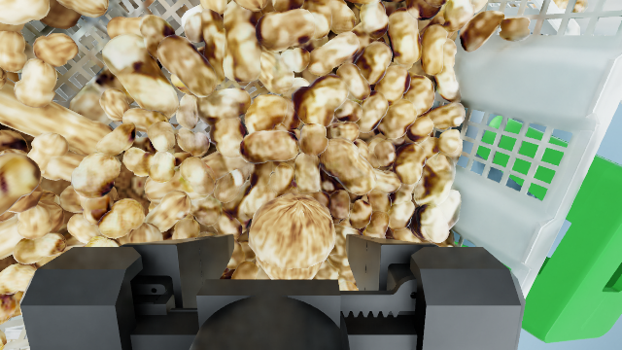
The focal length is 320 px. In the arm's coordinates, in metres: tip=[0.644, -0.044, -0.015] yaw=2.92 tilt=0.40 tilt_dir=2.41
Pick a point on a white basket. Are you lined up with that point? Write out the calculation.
White basket: at (538, 85)
Going straight down, the gripper lands at: (274, 209)
Error right in the image ≈ 0.196 m
Error up in the image ≈ 0.092 m
Image right, in the arm's axes = (cos(yaw), sin(yaw)) = (cos(2.92), sin(2.92)) = (-0.976, 0.220)
Image up, in the arm's axes = (-sin(yaw), cos(yaw)) = (-0.220, -0.976)
Move = error right × image right + error up × image up = 0.196 × (-0.976, 0.220) + 0.092 × (-0.220, -0.976) = (-0.212, -0.047) m
Goal = tip + move = (0.644, -0.044) + (-0.212, -0.047) = (0.432, -0.091) m
Length of the move = √((-0.212)² + (-0.047)²) = 0.217 m
Lined up (within 0.02 m)? 0.217 ≥ 0.02, so no
